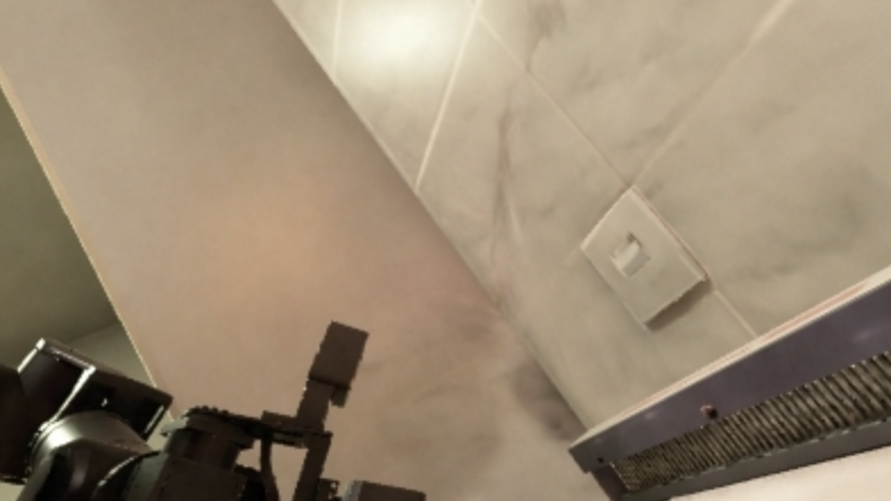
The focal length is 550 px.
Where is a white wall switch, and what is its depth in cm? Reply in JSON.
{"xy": [672, 257], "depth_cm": 54.9}
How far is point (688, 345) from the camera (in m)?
0.590
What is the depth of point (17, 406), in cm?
49.3
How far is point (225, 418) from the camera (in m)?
0.331
